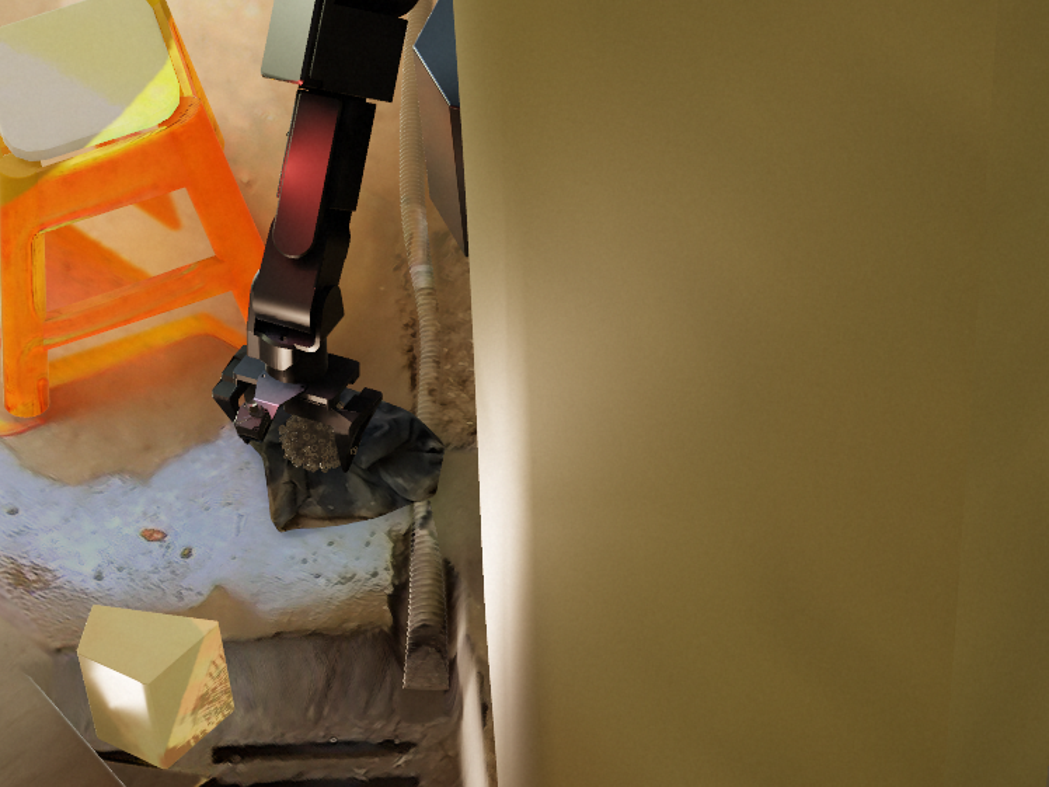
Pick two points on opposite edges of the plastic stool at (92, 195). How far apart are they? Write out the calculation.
Physical size ≈ 30.2 cm
Edges: (34, 15), (133, 322)
Apparent size = √((133 − 34)² + (322 − 15)²) = 323 px
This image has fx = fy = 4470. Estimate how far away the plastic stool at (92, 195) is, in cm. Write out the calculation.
Distance = focal length × physical size / apparent size = 4470 × 30.2 / 323 = 417.9 cm
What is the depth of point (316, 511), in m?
4.129
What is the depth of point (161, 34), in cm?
424.0
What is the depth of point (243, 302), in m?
4.245
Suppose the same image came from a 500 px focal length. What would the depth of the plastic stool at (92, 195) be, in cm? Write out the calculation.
Distance = focal length × physical size / apparent size = 500 × 30.2 / 323 = 46.7 cm
